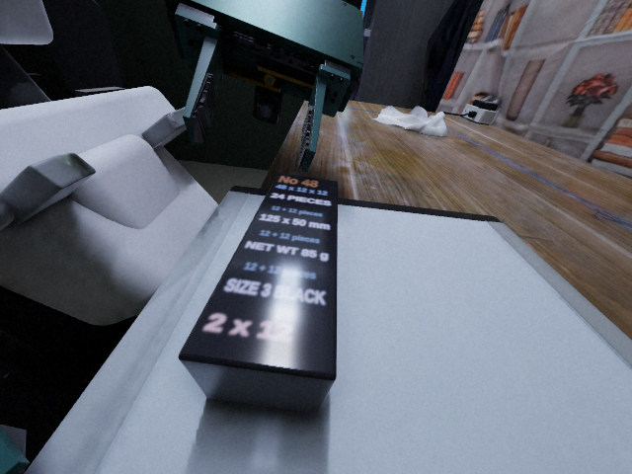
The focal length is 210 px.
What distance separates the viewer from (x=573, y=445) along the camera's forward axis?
8.6cm

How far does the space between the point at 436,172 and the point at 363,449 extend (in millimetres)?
373

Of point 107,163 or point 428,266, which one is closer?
point 428,266

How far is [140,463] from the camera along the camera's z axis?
0.07 meters

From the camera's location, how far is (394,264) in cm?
15.5

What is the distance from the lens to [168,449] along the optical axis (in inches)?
2.86

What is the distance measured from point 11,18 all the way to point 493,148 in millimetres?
863

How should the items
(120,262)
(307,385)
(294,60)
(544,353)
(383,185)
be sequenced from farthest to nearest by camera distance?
(120,262) > (383,185) > (294,60) > (544,353) > (307,385)

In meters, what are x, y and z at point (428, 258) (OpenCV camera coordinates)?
(0.086, 0.016, 0.165)

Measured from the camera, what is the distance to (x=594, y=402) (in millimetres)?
100

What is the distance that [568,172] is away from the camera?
1.453 ft

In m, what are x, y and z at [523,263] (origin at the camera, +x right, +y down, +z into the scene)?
(0.169, 0.021, 0.174)

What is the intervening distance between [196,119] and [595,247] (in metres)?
0.39

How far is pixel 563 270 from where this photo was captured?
0.628ft

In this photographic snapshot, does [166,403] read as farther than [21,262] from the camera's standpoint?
No

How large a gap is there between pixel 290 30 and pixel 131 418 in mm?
250

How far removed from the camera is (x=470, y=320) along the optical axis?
0.414ft
